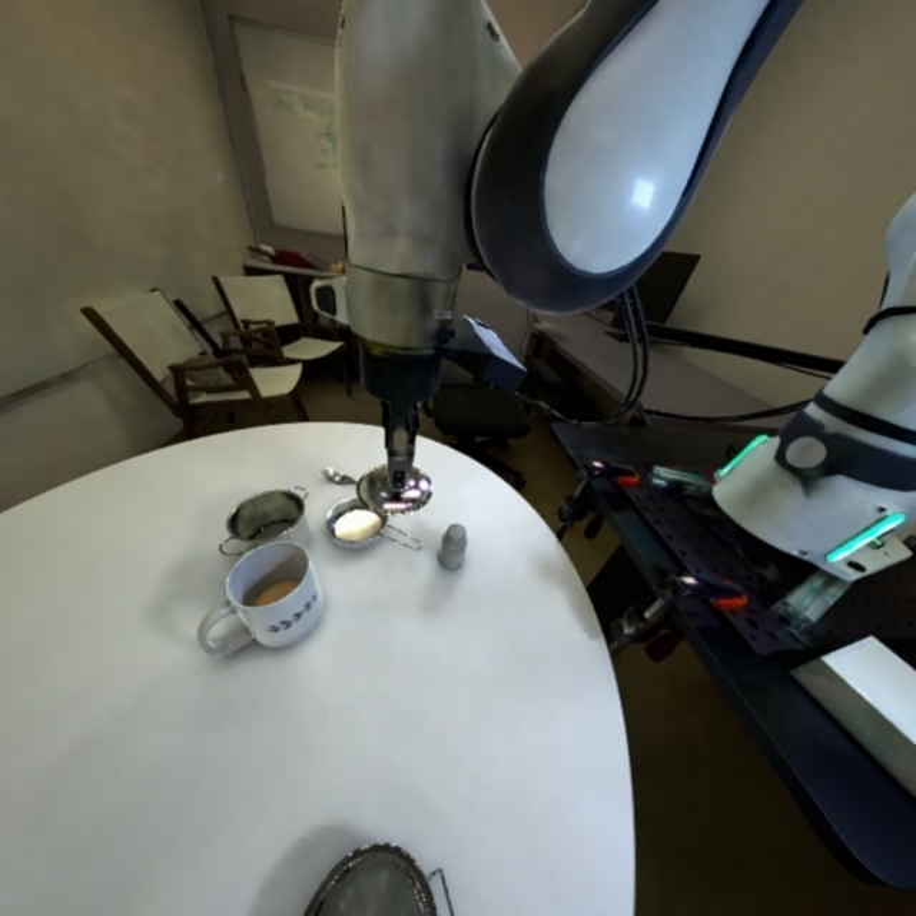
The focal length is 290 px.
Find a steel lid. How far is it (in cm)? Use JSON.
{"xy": [368, 488], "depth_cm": 35.4}
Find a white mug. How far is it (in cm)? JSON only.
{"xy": [282, 567], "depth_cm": 37.8}
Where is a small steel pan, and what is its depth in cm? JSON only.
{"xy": [368, 524], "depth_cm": 50.4}
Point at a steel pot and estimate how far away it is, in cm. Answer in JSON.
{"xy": [265, 521], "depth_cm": 47.2}
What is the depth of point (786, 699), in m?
0.272
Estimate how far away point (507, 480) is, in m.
1.783
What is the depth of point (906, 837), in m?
0.211
